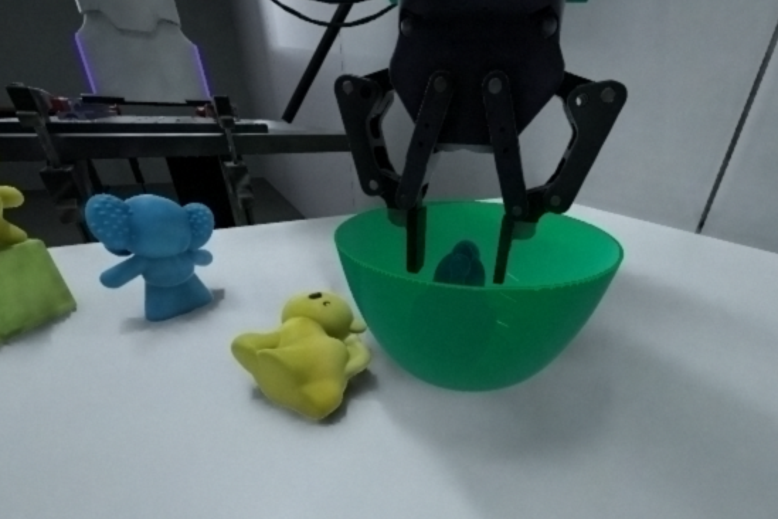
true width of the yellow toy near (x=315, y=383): 0.068 m
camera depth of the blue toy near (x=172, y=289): 0.259 m
